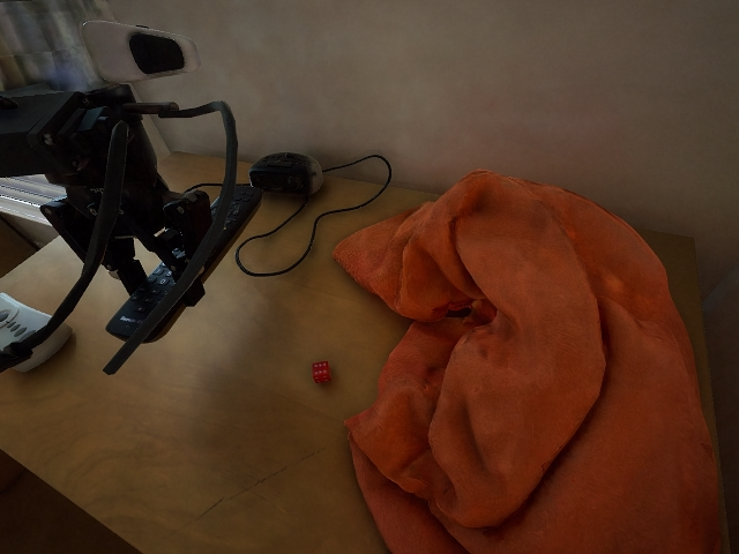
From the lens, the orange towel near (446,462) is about 23.4 cm away.
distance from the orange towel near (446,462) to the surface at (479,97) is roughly 38.9 cm
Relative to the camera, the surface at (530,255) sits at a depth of 24.5 cm.
